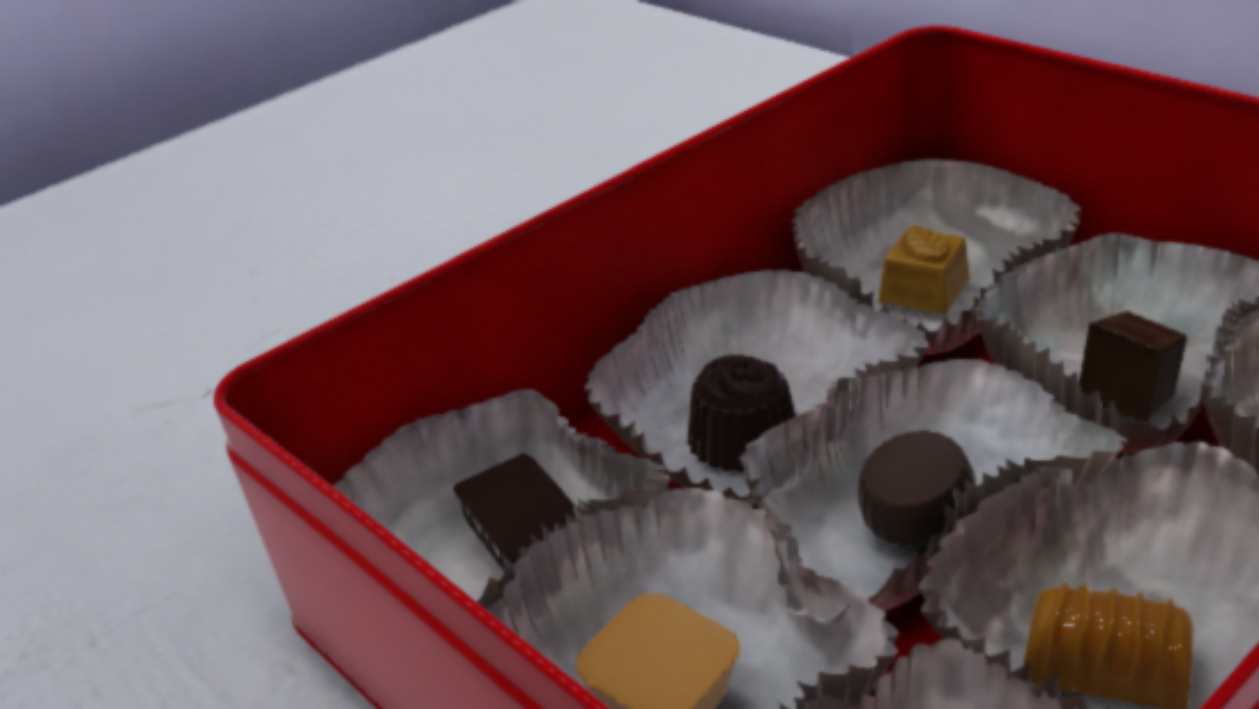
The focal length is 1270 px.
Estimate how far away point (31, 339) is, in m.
0.420
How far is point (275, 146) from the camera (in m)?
0.526
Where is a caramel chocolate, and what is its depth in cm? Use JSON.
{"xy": [1080, 622], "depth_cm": 25.1}
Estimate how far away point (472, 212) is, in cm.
46.0
